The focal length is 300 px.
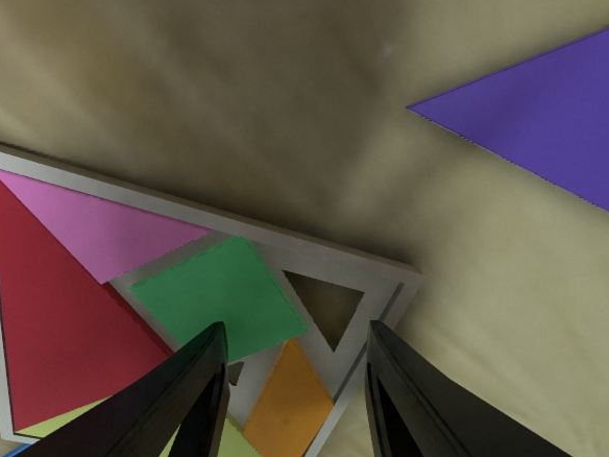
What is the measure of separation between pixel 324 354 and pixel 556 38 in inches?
4.35

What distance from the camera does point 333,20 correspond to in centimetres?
6.9

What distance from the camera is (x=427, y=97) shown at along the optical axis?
0.076 m

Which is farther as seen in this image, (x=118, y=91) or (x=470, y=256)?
(x=470, y=256)

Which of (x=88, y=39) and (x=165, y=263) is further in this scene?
(x=165, y=263)

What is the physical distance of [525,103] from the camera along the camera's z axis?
73 mm

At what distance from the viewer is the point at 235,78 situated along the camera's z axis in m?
0.074

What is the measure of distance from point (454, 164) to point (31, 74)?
0.109 meters

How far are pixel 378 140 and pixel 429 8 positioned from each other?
1.17 inches

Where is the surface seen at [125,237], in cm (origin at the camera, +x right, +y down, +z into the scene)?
(-5.0, 0.2, 8.5)

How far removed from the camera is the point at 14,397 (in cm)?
11.4

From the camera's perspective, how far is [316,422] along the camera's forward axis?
0.396 feet

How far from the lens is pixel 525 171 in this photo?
8.4cm

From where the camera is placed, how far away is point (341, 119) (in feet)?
0.255

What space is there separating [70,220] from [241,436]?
0.104 meters

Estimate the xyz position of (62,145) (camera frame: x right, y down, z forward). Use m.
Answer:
(-0.064, -0.022, 0.081)

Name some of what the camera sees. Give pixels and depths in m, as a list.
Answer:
- white tangram board (325, 258): 0.088 m
